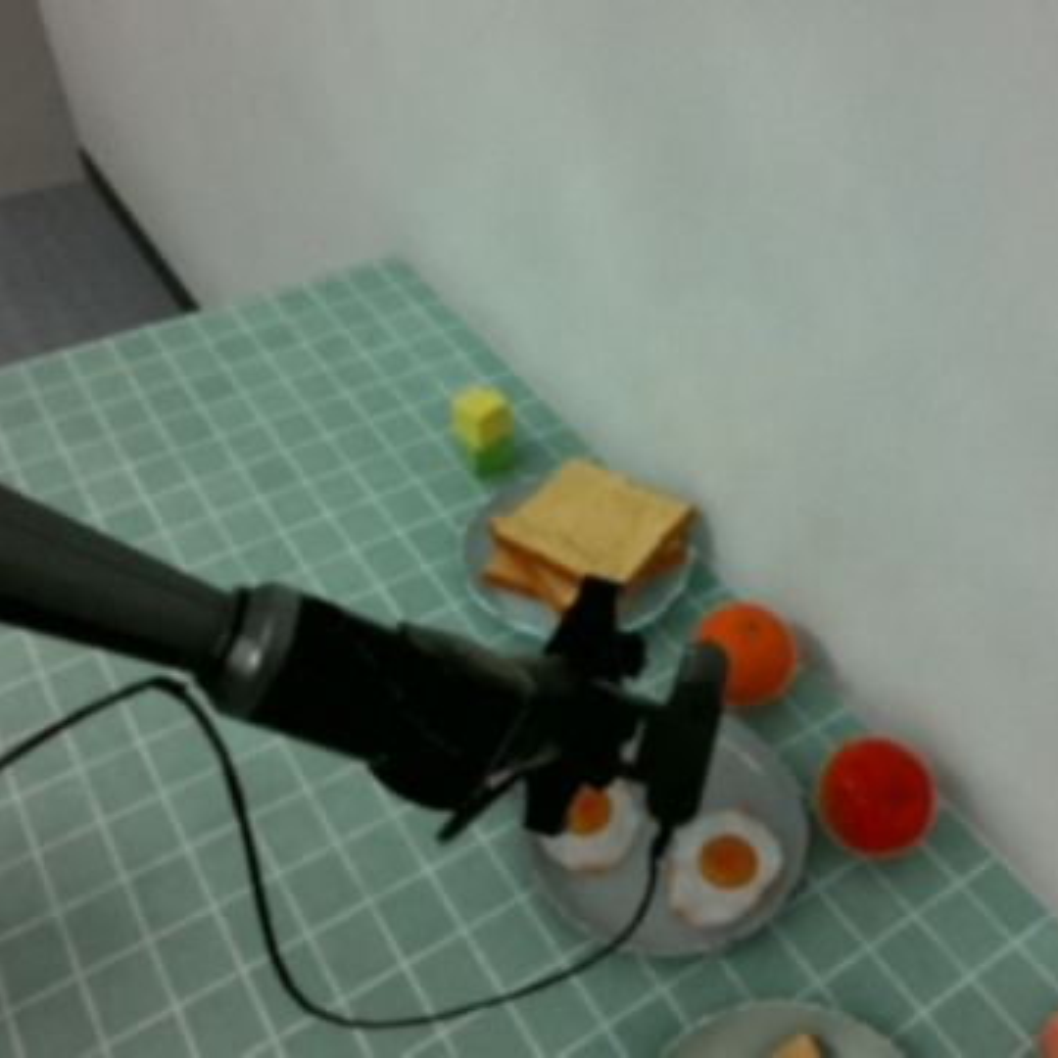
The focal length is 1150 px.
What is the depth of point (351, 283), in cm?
118.9
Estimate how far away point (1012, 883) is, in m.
0.732
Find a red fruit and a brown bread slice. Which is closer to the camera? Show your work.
Red fruit: pixel (886, 806), depth ≈ 69.5 cm
Brown bread slice: pixel (580, 521), depth ≈ 87.9 cm
Depths: 69.5 < 87.9
Closer to the camera: red fruit
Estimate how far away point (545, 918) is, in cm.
69.8
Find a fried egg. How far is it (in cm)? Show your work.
Position in the image: (712, 886)
Edges: (670, 866), (781, 866)
Size in the image = 781 - 670 = 111 px
Physical size ≈ 6.9 cm
Depth = focal length × physical size / size in the image = 1150 × 6.9 / 111 = 71.5 cm
